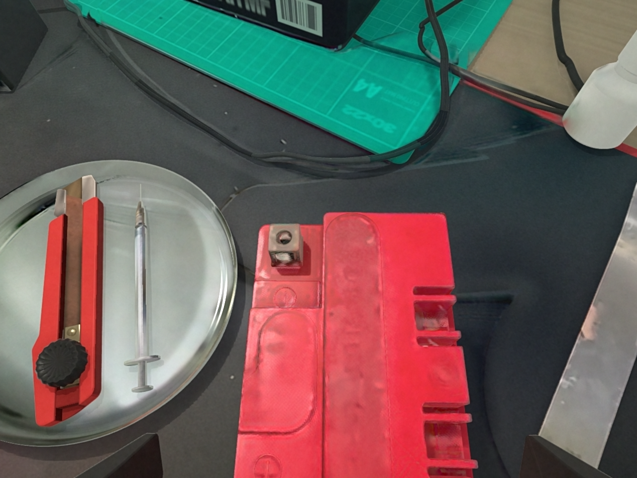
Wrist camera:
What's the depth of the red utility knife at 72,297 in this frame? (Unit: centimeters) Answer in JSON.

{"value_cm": 22.2}

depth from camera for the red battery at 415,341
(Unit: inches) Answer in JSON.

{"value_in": 5.1}

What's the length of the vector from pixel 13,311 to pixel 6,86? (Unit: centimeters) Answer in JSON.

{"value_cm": 16.7}

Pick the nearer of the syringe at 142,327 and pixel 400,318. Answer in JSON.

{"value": "pixel 400,318"}

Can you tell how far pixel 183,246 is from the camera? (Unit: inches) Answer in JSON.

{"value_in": 9.4}

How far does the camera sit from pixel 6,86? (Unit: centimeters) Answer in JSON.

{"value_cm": 29.2}

